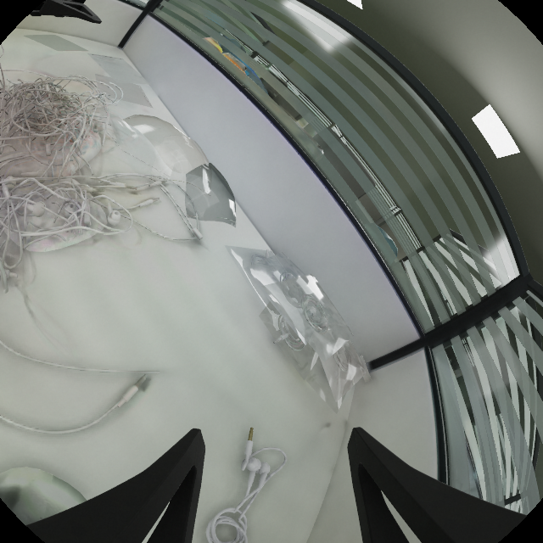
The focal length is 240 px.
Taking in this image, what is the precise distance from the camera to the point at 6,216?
98mm

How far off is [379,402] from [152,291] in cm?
32.3

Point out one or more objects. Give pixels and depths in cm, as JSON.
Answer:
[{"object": "filled clear bag", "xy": [288, 296], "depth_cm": 25.2}, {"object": "white earphones", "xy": [251, 463], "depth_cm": 15.2}]

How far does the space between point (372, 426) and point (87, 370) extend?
31.9cm

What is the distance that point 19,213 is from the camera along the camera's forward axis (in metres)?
0.112

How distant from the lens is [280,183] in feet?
1.161

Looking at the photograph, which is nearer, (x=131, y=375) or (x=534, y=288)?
(x=131, y=375)

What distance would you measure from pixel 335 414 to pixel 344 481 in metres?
0.101

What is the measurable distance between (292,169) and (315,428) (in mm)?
352

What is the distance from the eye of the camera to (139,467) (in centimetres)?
10.7

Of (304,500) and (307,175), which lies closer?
(304,500)

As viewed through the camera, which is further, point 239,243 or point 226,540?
point 239,243

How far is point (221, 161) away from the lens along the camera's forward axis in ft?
1.252

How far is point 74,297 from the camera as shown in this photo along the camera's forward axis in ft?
0.447

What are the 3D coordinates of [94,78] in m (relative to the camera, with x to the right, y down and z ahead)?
(-0.319, -0.348, 0.256)

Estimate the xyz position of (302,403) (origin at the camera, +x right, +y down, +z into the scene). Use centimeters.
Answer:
(3.6, 15.5, 25.6)

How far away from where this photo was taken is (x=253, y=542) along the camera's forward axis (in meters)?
0.111

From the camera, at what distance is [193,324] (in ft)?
0.691
